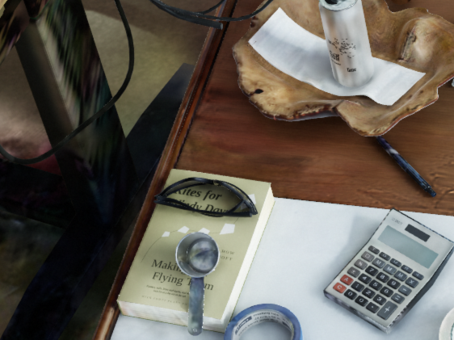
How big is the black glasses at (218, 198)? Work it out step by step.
Physical span: about 12.0 cm
Edges: (165, 188), (255, 206)
Span in the image = sqrt((255 - 165)^2 + (206 - 188)^2) = 92 px
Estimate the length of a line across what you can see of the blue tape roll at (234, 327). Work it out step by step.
Physical span: about 8.6 cm
Edges: (230, 321), (299, 321)
Span in the image = 299 - 230 = 69 px
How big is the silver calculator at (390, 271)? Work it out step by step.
Physical span: about 14.5 cm
Edges: (355, 314), (428, 227)
Span in the image = sqrt((428 - 355)^2 + (314 - 227)^2) = 114 px
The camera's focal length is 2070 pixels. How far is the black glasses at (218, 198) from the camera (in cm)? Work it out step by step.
Distance = focal length * physical span / span in the image = 2070 * 12.0 / 92 = 270.0 cm
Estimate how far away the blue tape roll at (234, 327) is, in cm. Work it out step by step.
Distance = focal length * physical span / span in the image = 2070 * 8.6 / 69 = 258.0 cm
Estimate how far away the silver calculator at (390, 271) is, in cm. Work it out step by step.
Distance = focal length * physical span / span in the image = 2070 * 14.5 / 114 = 263.3 cm
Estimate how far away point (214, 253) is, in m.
2.573
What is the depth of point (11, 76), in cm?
343.9
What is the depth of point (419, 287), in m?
2.542
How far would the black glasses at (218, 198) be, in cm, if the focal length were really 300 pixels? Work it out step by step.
Distance = focal length * physical span / span in the image = 300 * 12.0 / 92 = 39.1 cm
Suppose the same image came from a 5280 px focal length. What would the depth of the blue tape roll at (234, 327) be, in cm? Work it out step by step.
Distance = focal length * physical span / span in the image = 5280 * 8.6 / 69 = 658.1 cm
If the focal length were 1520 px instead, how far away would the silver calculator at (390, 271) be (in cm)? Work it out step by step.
Distance = focal length * physical span / span in the image = 1520 * 14.5 / 114 = 193.3 cm
